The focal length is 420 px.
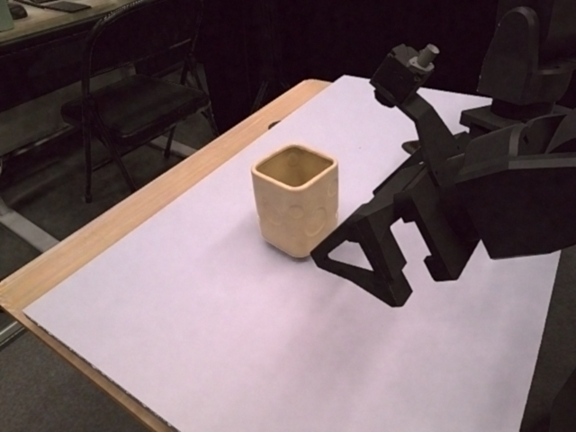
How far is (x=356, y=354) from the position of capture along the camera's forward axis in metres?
0.408

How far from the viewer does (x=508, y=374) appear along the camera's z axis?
379 millimetres

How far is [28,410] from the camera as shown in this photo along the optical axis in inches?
41.38

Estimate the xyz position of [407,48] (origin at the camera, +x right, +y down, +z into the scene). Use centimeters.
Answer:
(7.4, -10.4, 25.6)

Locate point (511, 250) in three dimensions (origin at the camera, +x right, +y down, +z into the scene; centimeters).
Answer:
(12.5, 1.9, 23.2)

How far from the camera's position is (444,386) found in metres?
0.375

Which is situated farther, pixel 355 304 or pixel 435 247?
pixel 355 304

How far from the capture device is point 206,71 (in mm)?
1780

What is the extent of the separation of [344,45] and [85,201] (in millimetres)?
1284

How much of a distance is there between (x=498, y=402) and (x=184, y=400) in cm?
27.8

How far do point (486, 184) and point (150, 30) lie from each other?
1.275 metres

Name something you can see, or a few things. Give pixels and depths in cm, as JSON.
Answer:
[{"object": "phone", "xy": [74, 7], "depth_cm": 125.2}, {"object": "folding chair", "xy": [139, 36], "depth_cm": 123.4}, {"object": "beige square cup", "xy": [310, 202], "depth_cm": 45.9}]

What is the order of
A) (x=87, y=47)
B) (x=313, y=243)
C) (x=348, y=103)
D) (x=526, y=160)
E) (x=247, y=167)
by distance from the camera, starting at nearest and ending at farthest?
1. (x=526, y=160)
2. (x=313, y=243)
3. (x=247, y=167)
4. (x=348, y=103)
5. (x=87, y=47)

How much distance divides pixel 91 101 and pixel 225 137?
0.689 meters

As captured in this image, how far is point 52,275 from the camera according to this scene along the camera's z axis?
554 mm

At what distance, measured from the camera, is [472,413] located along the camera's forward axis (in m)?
0.354

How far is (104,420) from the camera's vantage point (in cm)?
101.8

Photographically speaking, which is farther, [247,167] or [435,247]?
[247,167]
